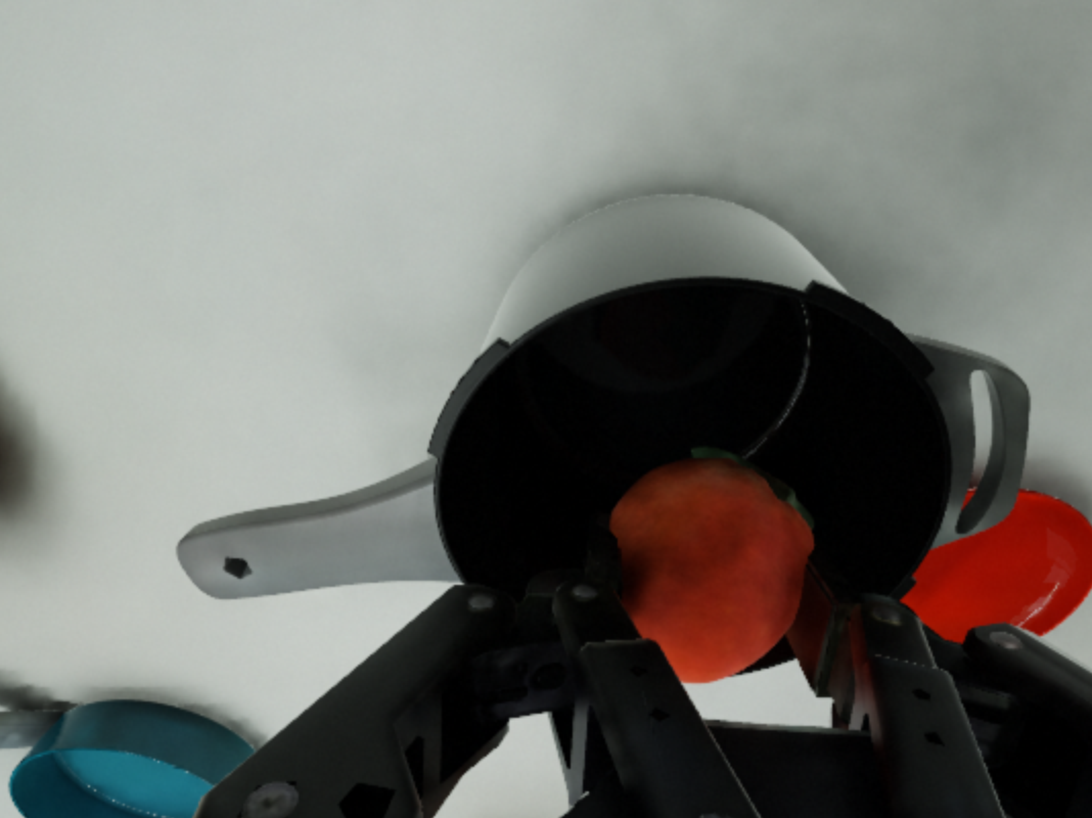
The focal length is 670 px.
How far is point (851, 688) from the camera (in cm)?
12.3
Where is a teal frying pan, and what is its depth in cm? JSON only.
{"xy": [78, 780], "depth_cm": 35.7}
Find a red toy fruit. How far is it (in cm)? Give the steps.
Position in the image: (677, 522)
Endpoints: (650, 471), (776, 643)
Apparent span = √((776 − 650)² + (643 − 471)²) = 213 px
Actual span ≈ 4.7 cm
Depth = focal length × actual span / apparent span = 670 × 4.7 / 213 = 14.8 cm
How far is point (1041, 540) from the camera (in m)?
0.250
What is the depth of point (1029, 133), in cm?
17.9
